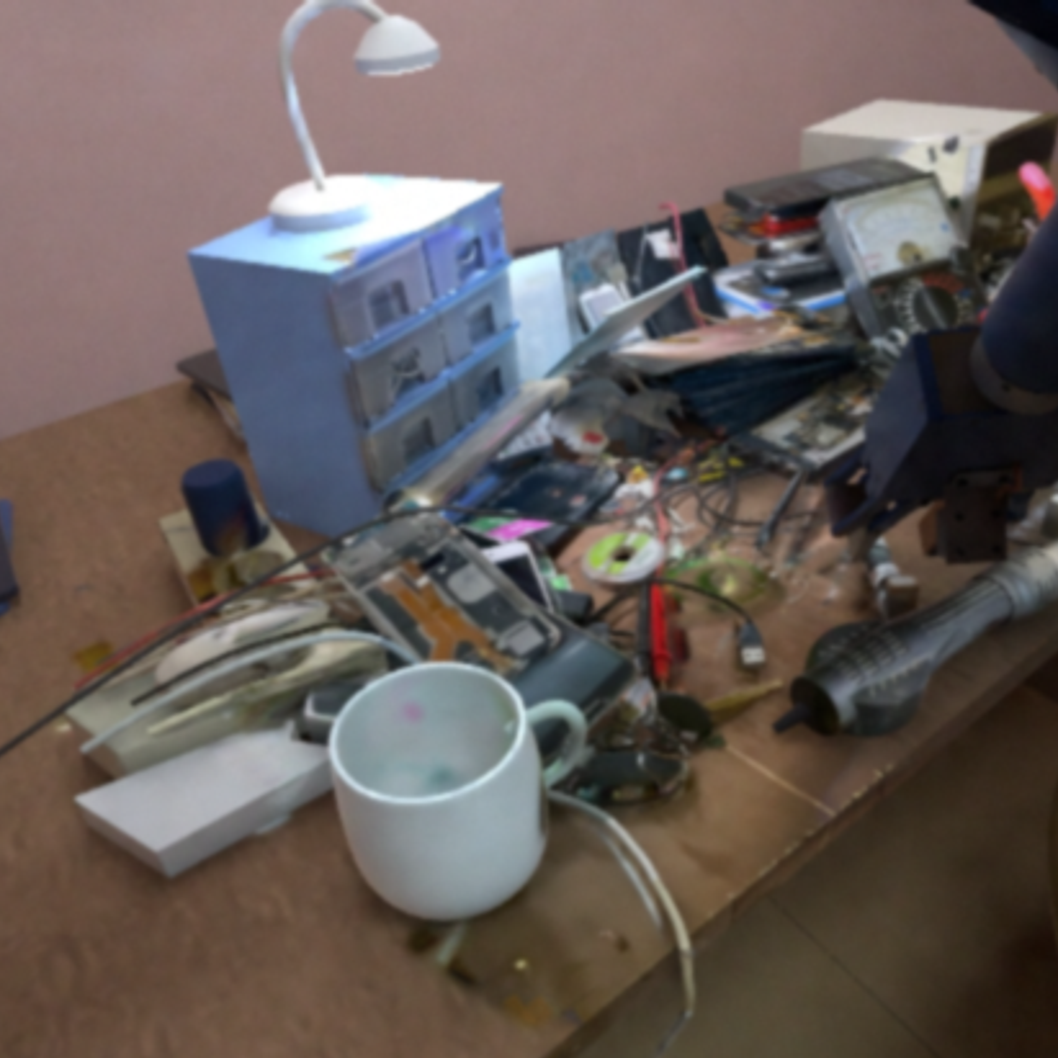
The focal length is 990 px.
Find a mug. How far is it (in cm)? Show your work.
Position in the image: (438, 822)
Edges: (393, 905), (483, 669)
Span in pixels = √((483 - 393)² + (905 - 669)²) = 253 px
Actual span ≈ 11.1 cm
Depth = focal length × actual span / span in pixels = 990 × 11.1 / 253 = 43.4 cm
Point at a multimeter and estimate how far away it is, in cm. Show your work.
Position in the image: (915, 266)
Edges: (847, 286), (963, 236)
Span in pixels = √((963 - 847)² + (286 - 236)²) = 126 px
Actual span ≈ 10.6 cm
Depth = focal length × actual span / span in pixels = 990 × 10.6 / 126 = 83.3 cm
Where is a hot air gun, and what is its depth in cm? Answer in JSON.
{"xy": [884, 655], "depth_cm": 50.5}
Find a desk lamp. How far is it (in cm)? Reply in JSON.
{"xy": [312, 214], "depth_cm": 61.9}
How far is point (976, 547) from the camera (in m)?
0.449
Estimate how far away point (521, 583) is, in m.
0.599
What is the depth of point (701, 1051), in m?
1.144
